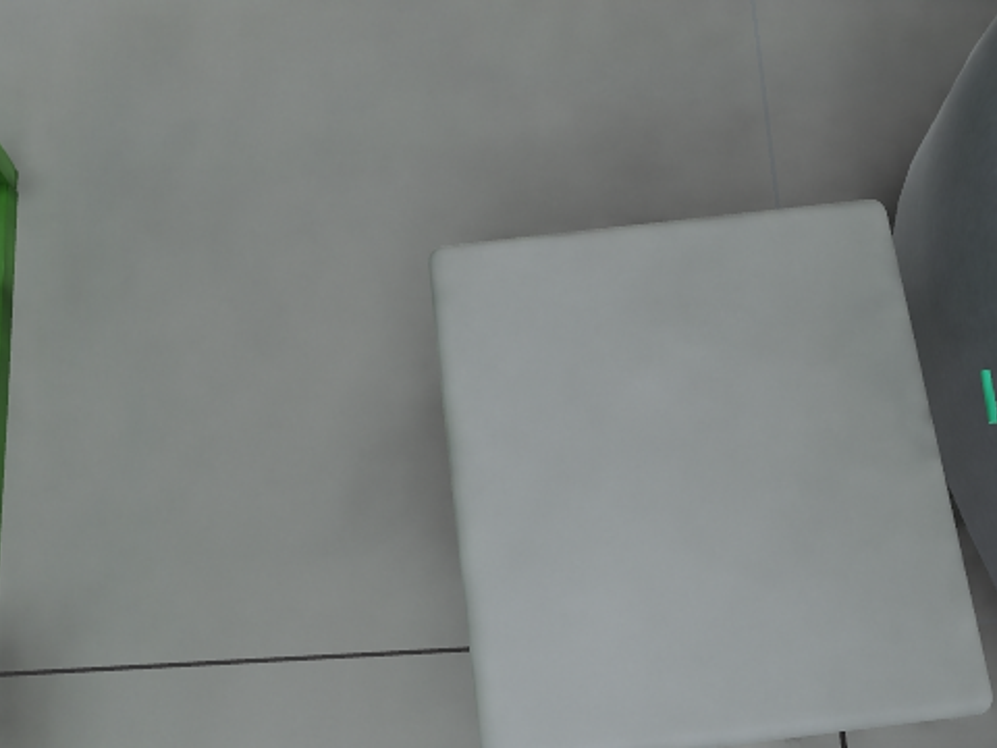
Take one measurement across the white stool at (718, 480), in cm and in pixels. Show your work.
True size ≈ 22.7 cm
Edges: (455, 510), (940, 456)
Size in the image = sqrt((940 - 455)^2 + (510 - 456)^2) = 488 px
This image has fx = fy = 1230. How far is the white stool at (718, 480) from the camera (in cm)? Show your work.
Distance from the camera = focal length * true size / size in the image = 1230 * 22.7 / 488 = 57.2 cm
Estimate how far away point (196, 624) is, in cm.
73.4
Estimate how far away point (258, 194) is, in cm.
81.0
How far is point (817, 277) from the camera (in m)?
0.597
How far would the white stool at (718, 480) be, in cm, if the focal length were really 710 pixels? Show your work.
Distance from the camera = focal length * true size / size in the image = 710 * 22.7 / 488 = 33.0 cm
